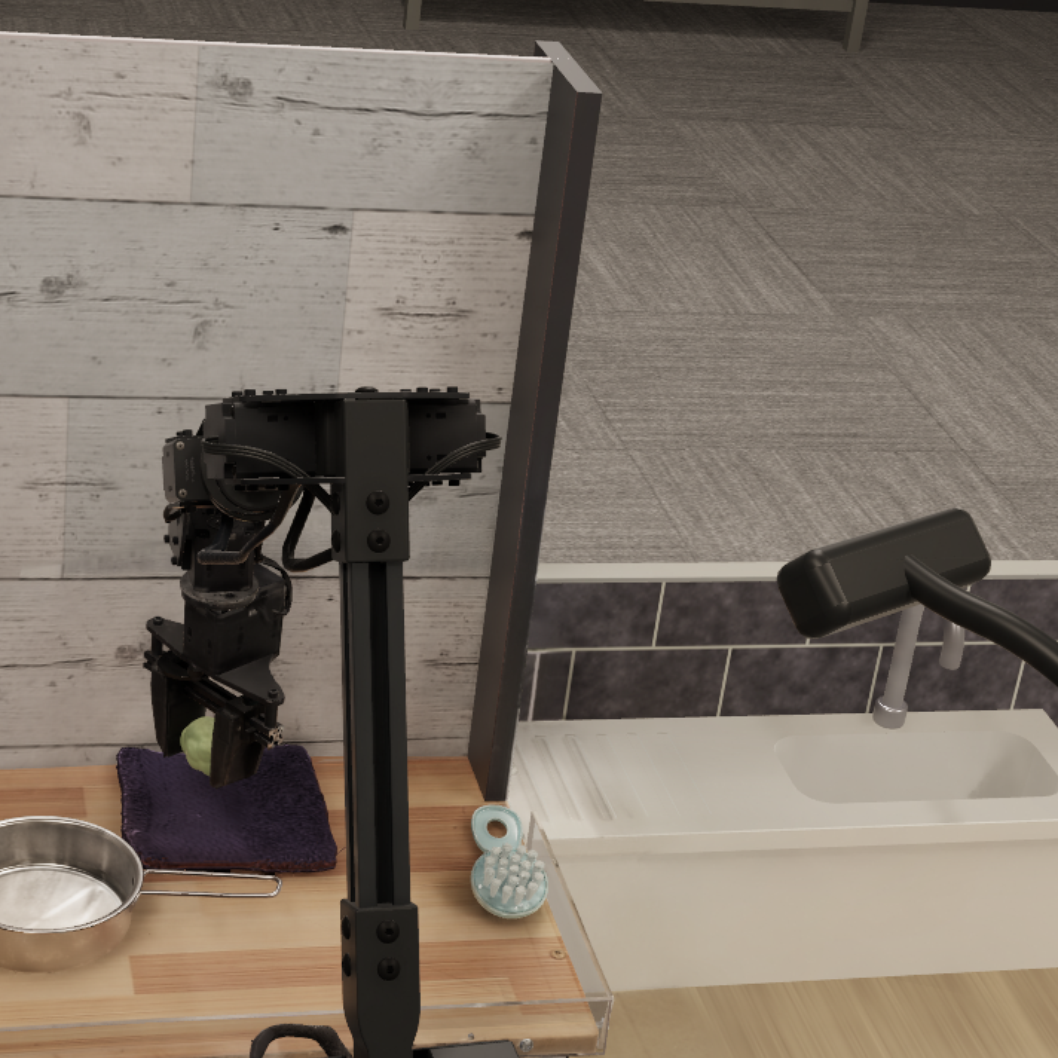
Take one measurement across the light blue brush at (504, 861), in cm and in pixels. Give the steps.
Physical span ~ 3.8 cm
Opposite edges: (475, 861), (545, 861)
Span in the image = 545 - 475 = 70 px
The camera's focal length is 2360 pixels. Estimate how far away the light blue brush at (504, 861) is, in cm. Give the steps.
Depth = focal length * physical span / span in the image = 2360 * 3.8 / 70 = 128.1 cm
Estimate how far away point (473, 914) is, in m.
1.23
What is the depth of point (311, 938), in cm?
119.9
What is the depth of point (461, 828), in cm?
130.1
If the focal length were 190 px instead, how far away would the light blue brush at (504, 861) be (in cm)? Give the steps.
Depth = focal length * physical span / span in the image = 190 * 3.8 / 70 = 10.3 cm
